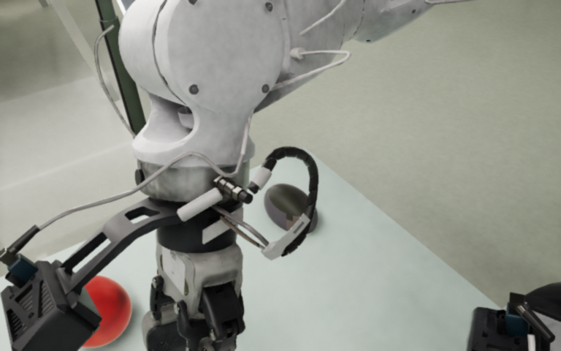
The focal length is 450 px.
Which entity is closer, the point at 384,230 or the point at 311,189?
the point at 311,189

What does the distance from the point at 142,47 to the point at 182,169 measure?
73 mm

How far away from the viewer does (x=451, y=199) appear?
5.689 feet

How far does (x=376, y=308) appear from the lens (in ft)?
1.695

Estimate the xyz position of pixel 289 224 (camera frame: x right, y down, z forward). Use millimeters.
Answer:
(12, 65, 604)

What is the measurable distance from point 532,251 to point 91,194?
1673 mm

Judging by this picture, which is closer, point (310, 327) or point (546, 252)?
point (310, 327)

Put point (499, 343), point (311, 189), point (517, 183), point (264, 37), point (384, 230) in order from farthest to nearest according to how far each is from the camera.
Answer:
point (517, 183)
point (384, 230)
point (311, 189)
point (264, 37)
point (499, 343)

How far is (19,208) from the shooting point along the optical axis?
180.4 centimetres

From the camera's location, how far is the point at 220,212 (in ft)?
0.930

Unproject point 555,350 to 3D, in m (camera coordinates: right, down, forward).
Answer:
(0.534, 0.340, 0.872)

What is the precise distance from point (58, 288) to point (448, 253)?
147.3 cm

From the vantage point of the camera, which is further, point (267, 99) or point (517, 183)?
point (517, 183)

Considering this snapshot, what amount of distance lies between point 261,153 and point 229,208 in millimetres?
1726

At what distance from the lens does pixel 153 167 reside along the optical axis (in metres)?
0.276

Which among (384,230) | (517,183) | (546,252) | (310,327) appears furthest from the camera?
(517,183)

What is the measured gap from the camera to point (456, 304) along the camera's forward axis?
51.6 cm

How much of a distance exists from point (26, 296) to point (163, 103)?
0.150 meters

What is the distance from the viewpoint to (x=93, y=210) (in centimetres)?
177.8

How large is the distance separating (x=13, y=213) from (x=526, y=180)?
2.051 m

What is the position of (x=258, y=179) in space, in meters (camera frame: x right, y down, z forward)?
(-0.012, 0.002, 0.257)

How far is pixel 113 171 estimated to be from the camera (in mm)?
1964

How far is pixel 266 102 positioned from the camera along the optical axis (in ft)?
1.026
